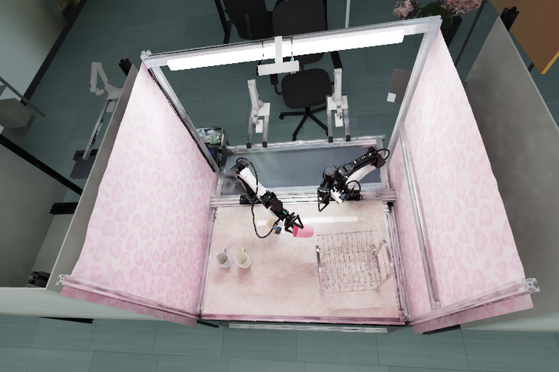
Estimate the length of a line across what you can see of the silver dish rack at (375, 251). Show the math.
Real size: about 32.6 cm
Edges: (317, 265), (391, 258)
Size in the image = sqrt((391 - 317)^2 + (265 - 258)^2) = 74 px
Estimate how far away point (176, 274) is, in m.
1.551
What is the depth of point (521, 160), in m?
1.018
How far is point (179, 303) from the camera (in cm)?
156.3
